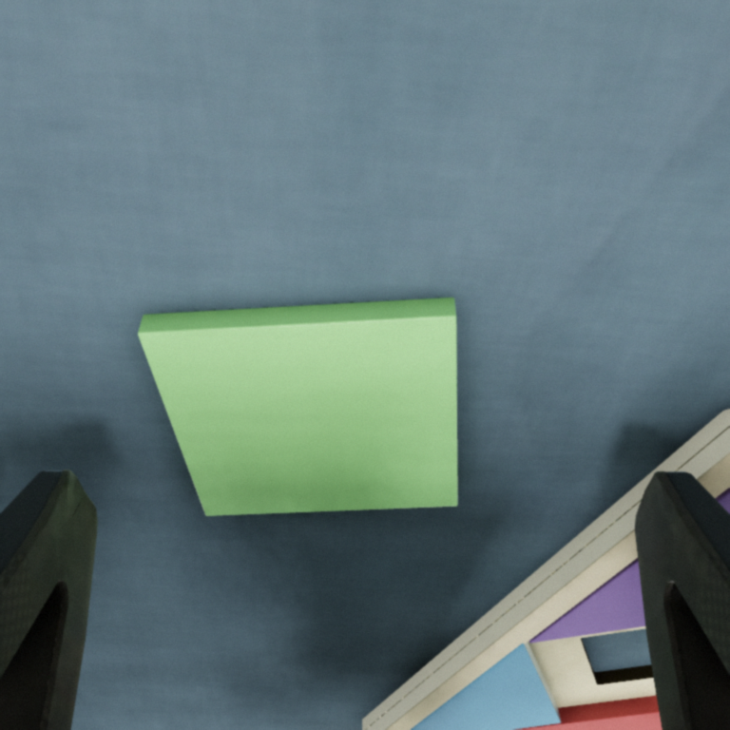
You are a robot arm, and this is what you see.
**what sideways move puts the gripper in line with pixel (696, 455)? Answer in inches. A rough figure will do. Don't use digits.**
right by two inches

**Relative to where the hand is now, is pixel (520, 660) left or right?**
right

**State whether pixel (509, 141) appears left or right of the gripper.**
right

